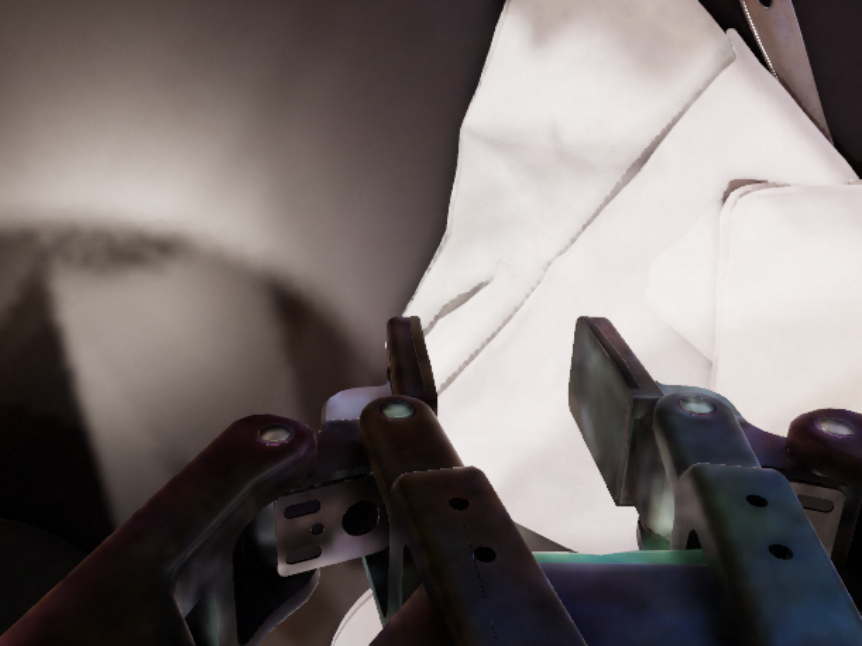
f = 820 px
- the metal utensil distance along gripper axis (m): 0.201
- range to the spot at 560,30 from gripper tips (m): 0.199
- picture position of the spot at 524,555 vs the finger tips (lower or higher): lower
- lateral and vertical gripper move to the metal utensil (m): right 0.153, up 0.049
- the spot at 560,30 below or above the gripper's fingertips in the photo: above
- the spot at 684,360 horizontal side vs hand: right
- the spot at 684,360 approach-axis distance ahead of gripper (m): 0.181
